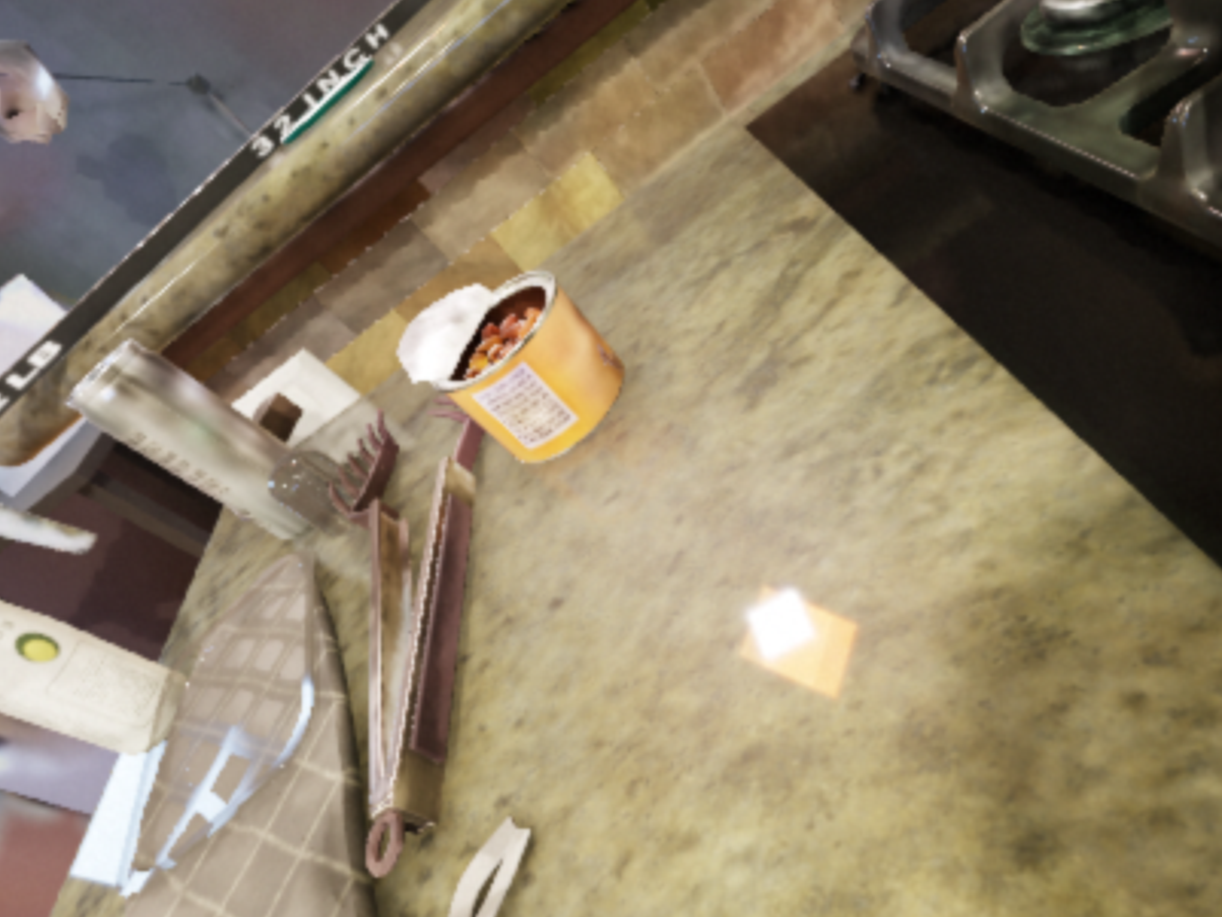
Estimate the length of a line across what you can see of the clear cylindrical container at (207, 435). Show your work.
Real span ≈ 5.6 cm
Opposite edges: (181, 478), (228, 402)
Span in pixels = √((228 − 181)² + (478 − 402)²) = 89 px
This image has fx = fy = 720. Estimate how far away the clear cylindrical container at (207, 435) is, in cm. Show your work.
Depth = focal length × real span ÷ span in pixels = 720 × 5.6 ÷ 89 = 45.3 cm
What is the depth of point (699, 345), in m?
0.381
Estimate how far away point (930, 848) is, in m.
0.182
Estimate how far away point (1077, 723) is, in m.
0.181
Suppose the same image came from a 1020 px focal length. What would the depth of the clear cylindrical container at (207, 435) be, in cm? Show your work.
Depth = focal length × real span ÷ span in pixels = 1020 × 5.6 ÷ 89 = 64.2 cm
